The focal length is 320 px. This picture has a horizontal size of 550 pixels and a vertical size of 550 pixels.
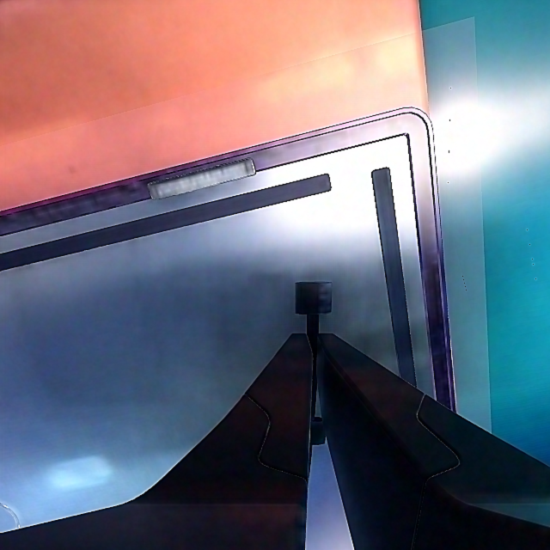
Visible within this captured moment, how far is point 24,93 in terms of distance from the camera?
0.273 feet

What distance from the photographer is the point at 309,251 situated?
94 millimetres

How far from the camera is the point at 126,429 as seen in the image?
4.48 inches

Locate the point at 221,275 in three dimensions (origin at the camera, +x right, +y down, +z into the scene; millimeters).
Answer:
(-16, 0, 96)

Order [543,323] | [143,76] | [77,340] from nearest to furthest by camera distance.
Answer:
[143,76] → [77,340] → [543,323]

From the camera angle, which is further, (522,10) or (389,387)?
(522,10)

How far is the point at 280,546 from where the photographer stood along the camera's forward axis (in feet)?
0.056

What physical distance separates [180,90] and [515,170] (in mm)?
108

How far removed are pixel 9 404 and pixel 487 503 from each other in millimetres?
139

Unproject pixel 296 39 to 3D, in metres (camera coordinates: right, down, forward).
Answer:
(0.005, -0.058, 0.080)

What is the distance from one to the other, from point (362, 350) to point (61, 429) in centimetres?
10.8

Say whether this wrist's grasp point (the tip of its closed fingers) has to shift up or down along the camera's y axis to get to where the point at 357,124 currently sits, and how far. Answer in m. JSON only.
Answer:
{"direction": "up", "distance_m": 0.059}

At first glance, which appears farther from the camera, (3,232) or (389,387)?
(3,232)

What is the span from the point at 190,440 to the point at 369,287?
0.271 ft

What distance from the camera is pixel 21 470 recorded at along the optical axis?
120 mm

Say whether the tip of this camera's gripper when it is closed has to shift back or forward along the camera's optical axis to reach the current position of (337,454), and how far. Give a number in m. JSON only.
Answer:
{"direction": "back", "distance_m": 0.022}

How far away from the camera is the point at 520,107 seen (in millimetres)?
102

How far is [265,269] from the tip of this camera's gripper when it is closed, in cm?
2.7

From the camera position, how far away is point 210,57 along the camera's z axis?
81 mm

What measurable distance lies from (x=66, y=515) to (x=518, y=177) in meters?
0.208

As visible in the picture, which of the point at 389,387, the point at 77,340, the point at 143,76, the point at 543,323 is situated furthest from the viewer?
the point at 543,323

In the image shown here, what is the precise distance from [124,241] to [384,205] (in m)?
0.074

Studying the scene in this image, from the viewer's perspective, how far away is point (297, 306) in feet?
0.263

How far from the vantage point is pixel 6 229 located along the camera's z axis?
3.60 inches

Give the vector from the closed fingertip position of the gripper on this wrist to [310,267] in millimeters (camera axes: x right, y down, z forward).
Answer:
(2, -23, 9)

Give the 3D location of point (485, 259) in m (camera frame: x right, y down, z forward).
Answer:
(0.076, -0.005, 0.117)
